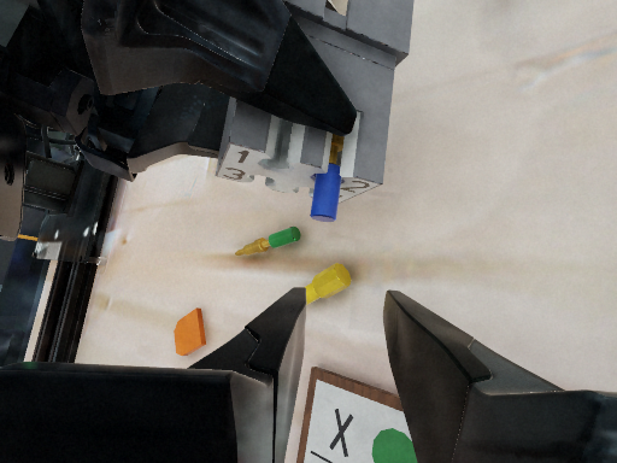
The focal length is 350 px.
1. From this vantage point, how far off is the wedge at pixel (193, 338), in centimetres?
It's about 25.8 centimetres away.
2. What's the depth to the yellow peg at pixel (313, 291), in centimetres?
19.1 centimetres or so.
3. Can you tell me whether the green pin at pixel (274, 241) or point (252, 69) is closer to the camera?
Point (252, 69) is closer to the camera.
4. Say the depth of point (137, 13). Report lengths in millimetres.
Roughly 79 millimetres.
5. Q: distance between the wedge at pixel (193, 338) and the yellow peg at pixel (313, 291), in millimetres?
They're about 119 millimetres apart.
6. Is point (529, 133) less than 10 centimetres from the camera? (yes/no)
No.
